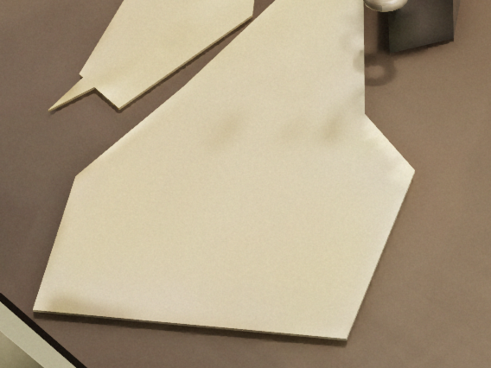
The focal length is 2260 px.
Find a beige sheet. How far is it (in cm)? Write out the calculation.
Position in the image: (199, 236)
Edges: (109, 148), (413, 175)
Size in the image = √((413 - 109)² + (175 - 148)²) = 305 px
True size ≈ 7.0 cm
Depth = focal length · true size / size in the image = 2260 · 7.0 / 305 = 51.9 cm
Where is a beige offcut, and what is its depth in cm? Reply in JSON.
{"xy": [133, 55], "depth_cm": 53.9}
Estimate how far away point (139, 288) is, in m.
0.48
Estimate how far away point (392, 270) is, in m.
0.48
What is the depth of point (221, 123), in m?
0.52
